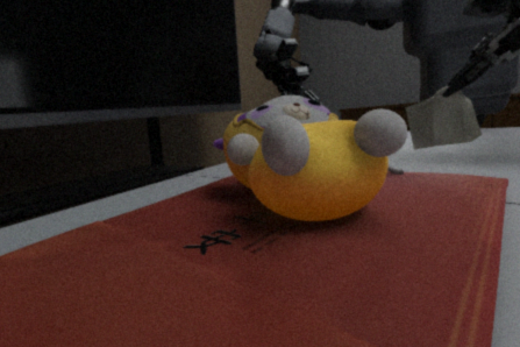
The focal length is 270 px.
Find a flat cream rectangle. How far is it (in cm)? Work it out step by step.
Position in the image: (451, 115)
Endpoints: (437, 91), (448, 144)
Span in the image = √((448 - 437)² + (144 - 91)²) = 54 px
Actual span ≈ 8.6 cm
Depth = focal length × actual span / span in the image = 270 × 8.6 / 54 = 43.0 cm
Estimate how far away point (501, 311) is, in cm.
12.9
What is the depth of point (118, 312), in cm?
13.9
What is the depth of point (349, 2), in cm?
92.5
